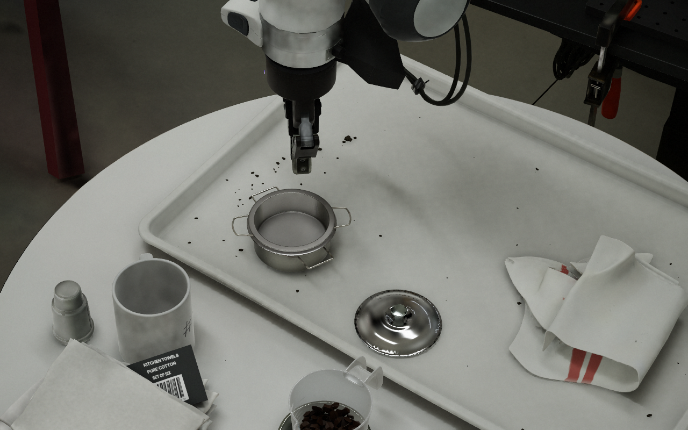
Q: Roughly how far is the white towel @ column 599, row 331 from the pot lid @ column 416, row 325 in the actual scene?
[a] 1.66 meters
[b] 0.20 meters
[c] 0.40 meters
[d] 0.81 meters
A: [b] 0.20 meters
Q: How far from the camera would you say the metal pot @ column 294, row 215 is?
[a] 1.80 meters
[b] 3.59 meters
[c] 0.91 meters
A: [a] 1.80 meters
Q: Give me the range from the camera to the pot lid @ column 416, row 325.
[a] 2.38 meters
[b] 1.69 meters
A: [b] 1.69 meters
Q: Range to pixel column 88, row 113?
[a] 3.01 meters
[b] 1.98 meters
[c] 4.57 meters
A: [a] 3.01 meters
Q: The white towel @ column 599, row 331 — depth?
[a] 1.65 meters
[b] 0.91 meters
[c] 3.00 meters
[d] 5.44 meters
A: [a] 1.65 meters
